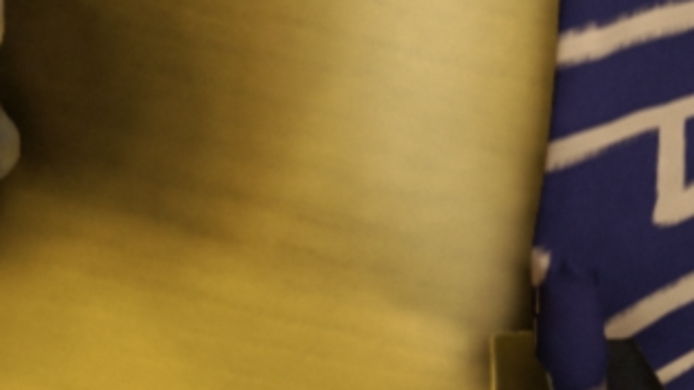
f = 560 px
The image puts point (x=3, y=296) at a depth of 4 inches.
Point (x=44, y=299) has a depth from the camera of 4 inches.
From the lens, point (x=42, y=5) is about 4 inches away.
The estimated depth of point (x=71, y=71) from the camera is 4 inches.
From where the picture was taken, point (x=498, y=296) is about 4 inches away.
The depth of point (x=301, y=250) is 4 inches.
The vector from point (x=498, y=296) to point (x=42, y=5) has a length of 3 inches.
